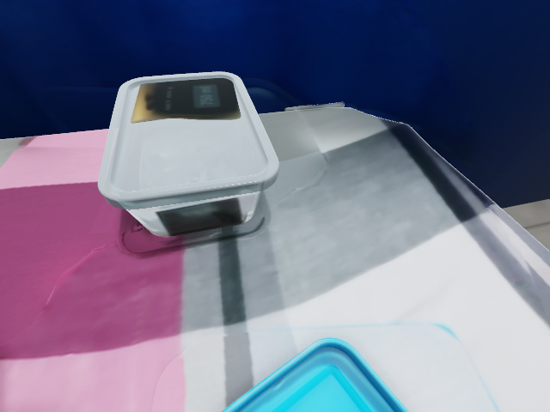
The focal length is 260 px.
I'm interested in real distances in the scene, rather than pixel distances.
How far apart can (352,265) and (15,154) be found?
1.110 ft

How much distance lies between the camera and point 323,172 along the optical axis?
26.4cm

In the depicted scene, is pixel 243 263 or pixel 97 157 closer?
pixel 243 263

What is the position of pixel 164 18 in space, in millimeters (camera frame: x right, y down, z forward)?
(-110, -187, 263)

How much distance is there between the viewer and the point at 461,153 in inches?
21.94

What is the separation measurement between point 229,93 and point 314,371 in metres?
0.229

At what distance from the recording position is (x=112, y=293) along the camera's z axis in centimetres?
18.0

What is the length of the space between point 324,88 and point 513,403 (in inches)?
14.00

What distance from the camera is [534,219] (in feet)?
2.663

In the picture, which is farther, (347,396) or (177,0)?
(177,0)

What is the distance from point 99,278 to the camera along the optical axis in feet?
0.611

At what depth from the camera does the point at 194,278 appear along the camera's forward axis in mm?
189

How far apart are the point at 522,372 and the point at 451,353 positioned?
41 millimetres

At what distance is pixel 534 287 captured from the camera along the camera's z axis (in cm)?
19.5

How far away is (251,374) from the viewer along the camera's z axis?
0.153m

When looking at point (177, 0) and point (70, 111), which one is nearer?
point (177, 0)

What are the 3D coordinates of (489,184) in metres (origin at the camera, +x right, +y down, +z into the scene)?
(0.561, -0.057, 0.691)

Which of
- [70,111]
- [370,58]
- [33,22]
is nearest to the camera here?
[33,22]

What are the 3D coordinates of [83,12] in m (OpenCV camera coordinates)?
(-0.178, -0.180, 0.246)

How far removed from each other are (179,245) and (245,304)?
7.1 cm

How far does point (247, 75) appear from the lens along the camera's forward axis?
1.071 ft

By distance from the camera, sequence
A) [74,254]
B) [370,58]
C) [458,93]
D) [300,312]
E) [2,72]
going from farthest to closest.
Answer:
[458,93], [370,58], [2,72], [74,254], [300,312]

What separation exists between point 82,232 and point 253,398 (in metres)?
0.177
